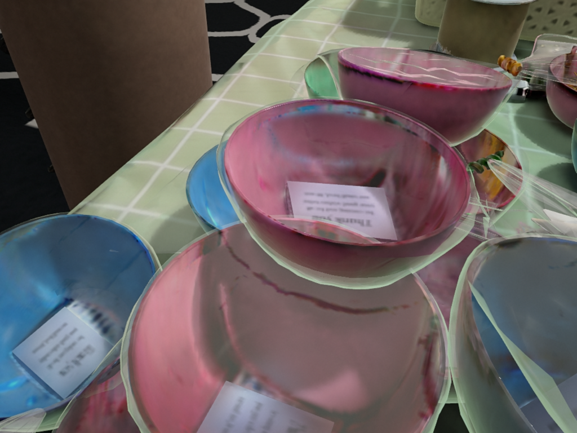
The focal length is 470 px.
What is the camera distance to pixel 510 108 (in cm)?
33.7

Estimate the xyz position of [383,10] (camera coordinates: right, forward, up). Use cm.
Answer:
(9.7, 48.4, 21.1)

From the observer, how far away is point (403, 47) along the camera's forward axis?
0.41 m

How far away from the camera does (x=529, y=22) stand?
415mm

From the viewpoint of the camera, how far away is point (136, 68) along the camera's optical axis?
383 millimetres

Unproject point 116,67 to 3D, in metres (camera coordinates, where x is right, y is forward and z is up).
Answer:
(-0.137, 0.377, 0.118)

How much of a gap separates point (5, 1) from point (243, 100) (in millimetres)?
193

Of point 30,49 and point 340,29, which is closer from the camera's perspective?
point 30,49

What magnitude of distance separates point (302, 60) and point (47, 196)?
2.094 ft

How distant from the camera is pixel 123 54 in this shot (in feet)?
1.22

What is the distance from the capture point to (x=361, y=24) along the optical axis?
1.490ft

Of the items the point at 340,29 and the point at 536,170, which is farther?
the point at 340,29

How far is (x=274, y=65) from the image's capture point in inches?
15.08

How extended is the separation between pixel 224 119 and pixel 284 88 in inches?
2.41

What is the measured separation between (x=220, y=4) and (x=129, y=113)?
1.36 m

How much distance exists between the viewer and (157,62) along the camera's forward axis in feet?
1.28
